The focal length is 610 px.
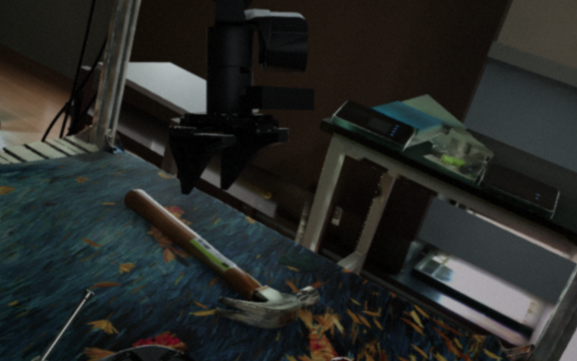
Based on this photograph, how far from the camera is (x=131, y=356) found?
60.4cm

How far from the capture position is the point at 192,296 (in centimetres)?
75.0

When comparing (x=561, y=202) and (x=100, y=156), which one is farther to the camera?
(x=561, y=202)

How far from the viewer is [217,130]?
749mm

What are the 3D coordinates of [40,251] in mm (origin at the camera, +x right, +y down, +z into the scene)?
(-302, 86, 748)

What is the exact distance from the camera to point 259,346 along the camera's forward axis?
0.70 meters

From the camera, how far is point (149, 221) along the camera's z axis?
2.895 feet

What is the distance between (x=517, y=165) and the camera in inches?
70.95

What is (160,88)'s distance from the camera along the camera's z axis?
1.60 meters

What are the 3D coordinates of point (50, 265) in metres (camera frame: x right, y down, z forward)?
(-0.282, 0.100, 0.728)

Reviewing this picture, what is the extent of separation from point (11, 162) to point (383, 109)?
3.941 ft

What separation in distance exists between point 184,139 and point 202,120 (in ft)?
0.11

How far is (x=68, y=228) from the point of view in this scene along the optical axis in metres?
0.81

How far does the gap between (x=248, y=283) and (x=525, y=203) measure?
90.1 centimetres

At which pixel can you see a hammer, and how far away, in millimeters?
[260,315], 720 millimeters

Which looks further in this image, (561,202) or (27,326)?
(561,202)

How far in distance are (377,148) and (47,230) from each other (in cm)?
98.0
